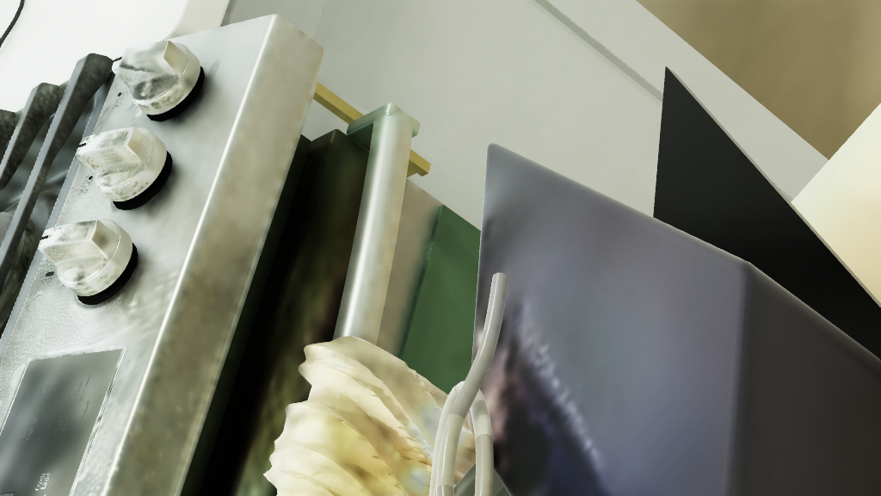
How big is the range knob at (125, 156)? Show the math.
Actual span ~ 5.0 cm
Endpoints: (92, 178), (156, 136)
Apparent span = sqrt((156 - 92)**2 + (178 - 136)**2) = 77 px
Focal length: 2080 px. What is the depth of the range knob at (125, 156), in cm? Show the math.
Depth = focal length * actual span / apparent span = 2080 * 5.0 / 77 = 135.1 cm
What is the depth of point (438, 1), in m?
1.663
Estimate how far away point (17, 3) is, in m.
1.728
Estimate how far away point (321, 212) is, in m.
1.422
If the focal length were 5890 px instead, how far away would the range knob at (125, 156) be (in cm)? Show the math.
Depth = focal length * actual span / apparent span = 5890 * 5.0 / 77 = 382.5 cm
